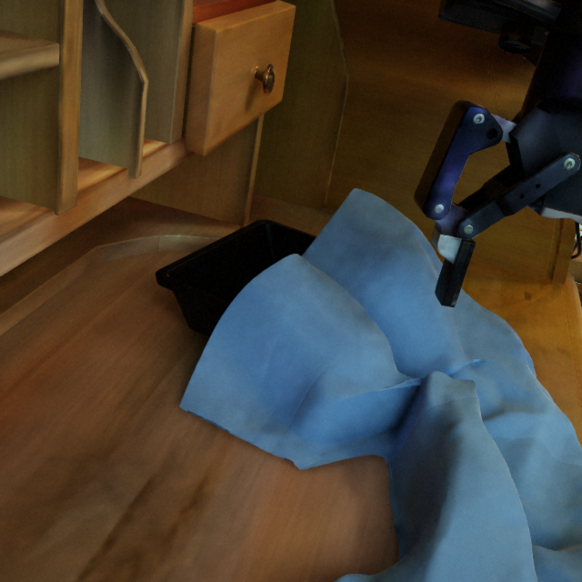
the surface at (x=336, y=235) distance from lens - 59.4 centimetres
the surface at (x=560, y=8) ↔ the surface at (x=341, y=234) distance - 27.9 centimetres
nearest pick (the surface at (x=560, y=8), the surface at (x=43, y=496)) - the surface at (x=560, y=8)
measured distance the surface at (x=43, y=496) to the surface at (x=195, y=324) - 20.3 centimetres
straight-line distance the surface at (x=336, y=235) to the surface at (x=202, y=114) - 15.6 centimetres
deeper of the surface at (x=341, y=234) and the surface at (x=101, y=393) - the surface at (x=341, y=234)
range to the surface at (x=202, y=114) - 50.2 centimetres
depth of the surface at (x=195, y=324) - 58.3 centimetres
